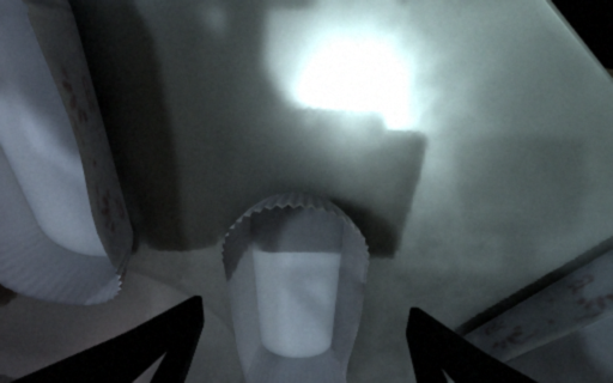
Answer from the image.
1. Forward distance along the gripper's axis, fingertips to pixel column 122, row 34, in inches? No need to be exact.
1 in
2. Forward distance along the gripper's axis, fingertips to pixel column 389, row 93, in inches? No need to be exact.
1 in
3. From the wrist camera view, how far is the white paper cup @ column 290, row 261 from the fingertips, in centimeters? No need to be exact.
4 cm
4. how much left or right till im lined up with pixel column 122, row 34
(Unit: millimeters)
68 mm left
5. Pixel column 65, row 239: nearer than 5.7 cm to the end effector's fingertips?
No
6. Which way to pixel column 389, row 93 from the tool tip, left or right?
Right
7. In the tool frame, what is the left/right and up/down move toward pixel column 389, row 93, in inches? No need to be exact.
1 in right / 3 in up
